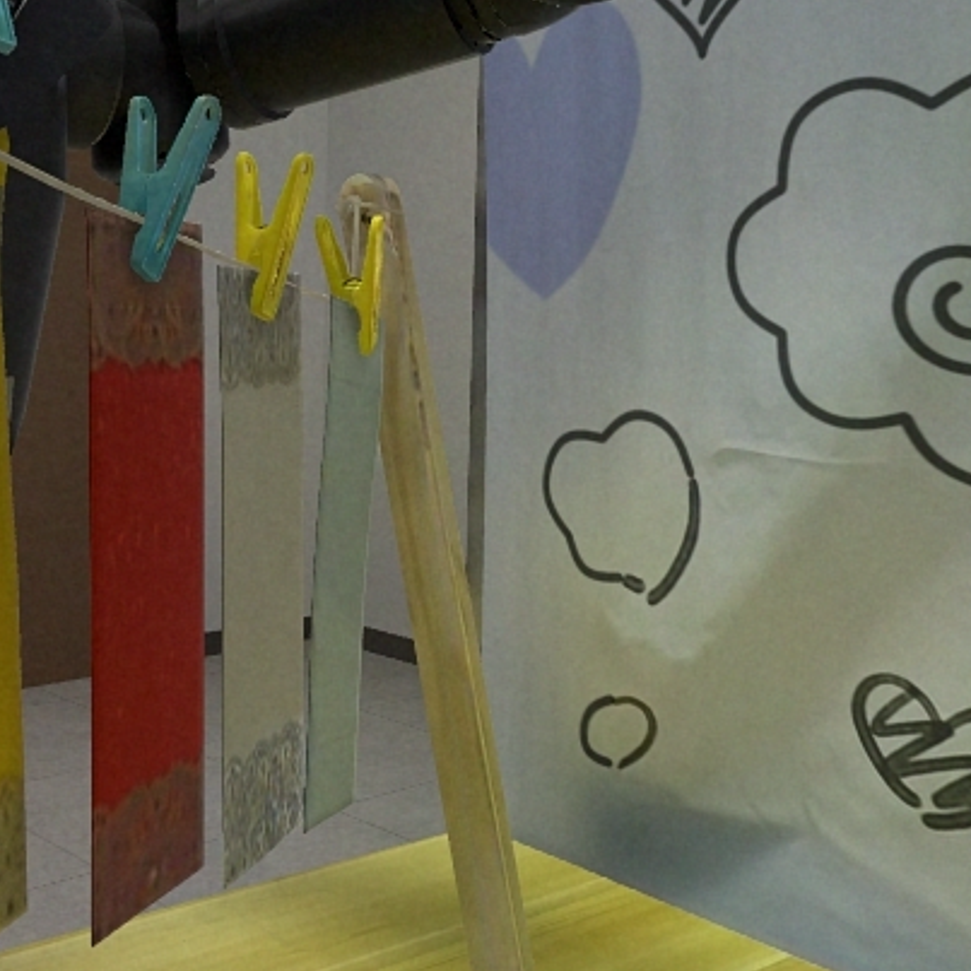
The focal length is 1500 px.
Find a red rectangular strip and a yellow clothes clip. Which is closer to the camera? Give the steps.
Red rectangular strip: at (138, 796), depth ≈ 44.2 cm
Yellow clothes clip: at (280, 239), depth ≈ 50.5 cm
Comparison: 44.2 < 50.5
Answer: red rectangular strip
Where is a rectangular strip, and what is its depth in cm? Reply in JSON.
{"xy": [263, 781], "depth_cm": 52.8}
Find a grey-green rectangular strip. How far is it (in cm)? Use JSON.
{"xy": [328, 615], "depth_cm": 59.2}
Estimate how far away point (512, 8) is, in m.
0.791
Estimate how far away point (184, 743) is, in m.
0.470
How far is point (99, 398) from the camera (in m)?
0.412
